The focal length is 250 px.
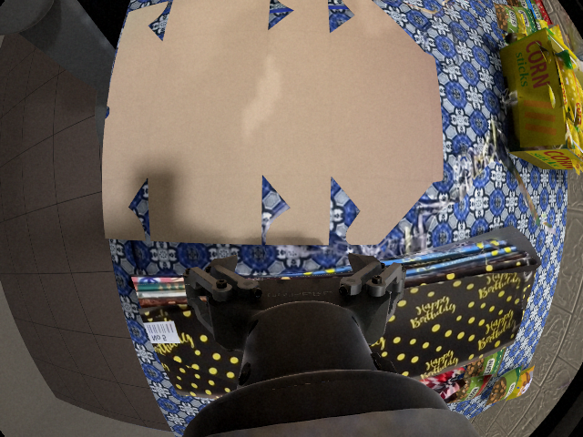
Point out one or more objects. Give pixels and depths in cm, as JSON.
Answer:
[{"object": "snack carton", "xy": [523, 84], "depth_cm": 20.6}, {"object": "nut bag", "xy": [510, 384], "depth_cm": 28.8}]

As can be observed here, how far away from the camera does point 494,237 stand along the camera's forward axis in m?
0.249

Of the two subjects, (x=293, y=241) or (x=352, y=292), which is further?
(x=293, y=241)

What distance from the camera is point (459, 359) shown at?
0.240 m

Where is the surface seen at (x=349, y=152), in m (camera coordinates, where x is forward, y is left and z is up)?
(0.252, -0.061, 0.070)

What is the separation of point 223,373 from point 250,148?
0.854 ft

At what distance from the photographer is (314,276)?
0.849ft

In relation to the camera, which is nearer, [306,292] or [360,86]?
[306,292]

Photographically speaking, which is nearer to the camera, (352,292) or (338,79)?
(352,292)

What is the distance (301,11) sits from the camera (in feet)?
0.740

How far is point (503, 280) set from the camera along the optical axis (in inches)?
8.27

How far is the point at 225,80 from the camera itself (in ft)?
0.773

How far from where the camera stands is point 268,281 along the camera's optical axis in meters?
0.137

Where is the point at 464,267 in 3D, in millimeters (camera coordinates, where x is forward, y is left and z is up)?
(223, -189, -53)

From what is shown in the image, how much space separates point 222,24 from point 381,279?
12.19 inches

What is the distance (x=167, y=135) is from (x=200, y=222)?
4.15 inches

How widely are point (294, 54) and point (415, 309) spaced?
1.004ft

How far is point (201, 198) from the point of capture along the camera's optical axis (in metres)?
0.252
